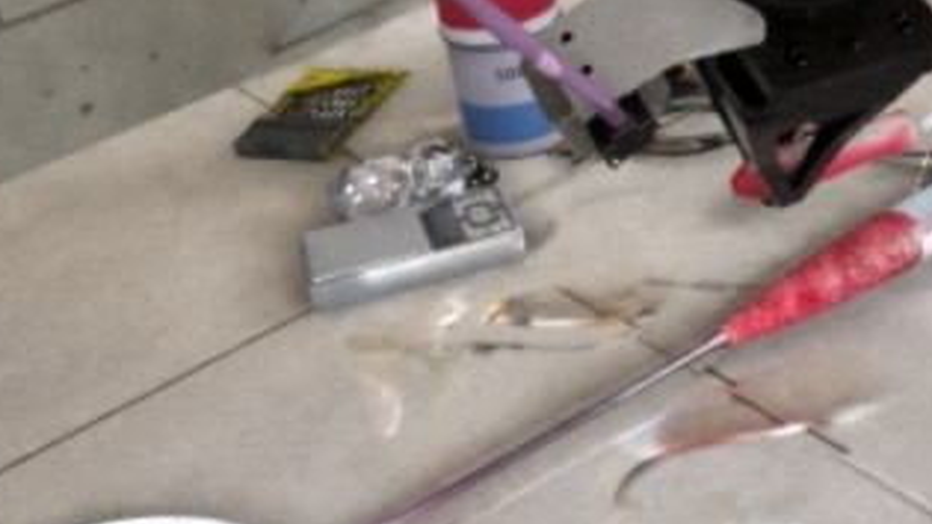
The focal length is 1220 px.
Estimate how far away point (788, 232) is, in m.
0.630
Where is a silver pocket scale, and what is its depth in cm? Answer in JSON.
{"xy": [368, 253], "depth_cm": 64.6}
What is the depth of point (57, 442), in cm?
59.5
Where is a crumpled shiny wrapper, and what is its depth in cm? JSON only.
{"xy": [386, 190], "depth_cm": 68.6}
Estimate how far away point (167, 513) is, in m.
0.540
